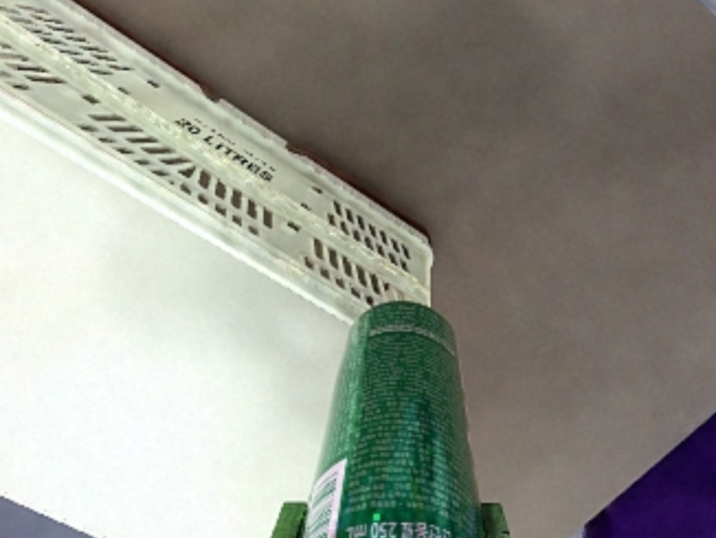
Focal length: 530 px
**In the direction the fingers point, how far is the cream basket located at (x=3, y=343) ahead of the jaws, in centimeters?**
13.7

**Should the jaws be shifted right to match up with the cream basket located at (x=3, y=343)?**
no

